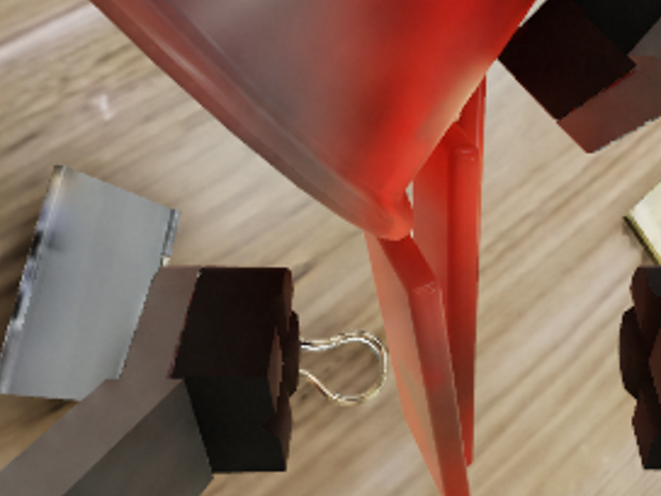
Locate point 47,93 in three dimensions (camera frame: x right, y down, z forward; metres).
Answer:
(-0.077, -0.043, 0.232)

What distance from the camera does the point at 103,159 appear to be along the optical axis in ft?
0.763

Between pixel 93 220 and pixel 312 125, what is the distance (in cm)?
16.4

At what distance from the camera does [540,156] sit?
0.263 meters

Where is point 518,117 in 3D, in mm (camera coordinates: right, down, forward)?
(63, -43, 264)

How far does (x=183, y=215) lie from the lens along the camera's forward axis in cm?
23.5

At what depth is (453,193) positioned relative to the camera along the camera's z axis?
7.6 cm

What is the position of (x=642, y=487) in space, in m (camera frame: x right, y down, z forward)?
(0.098, 0.075, 0.250)

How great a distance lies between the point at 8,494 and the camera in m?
0.073

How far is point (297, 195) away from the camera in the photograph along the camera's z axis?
0.243 m

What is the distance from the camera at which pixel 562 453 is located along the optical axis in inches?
9.71

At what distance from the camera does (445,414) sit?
3.16 inches

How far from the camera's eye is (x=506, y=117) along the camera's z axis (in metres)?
0.263
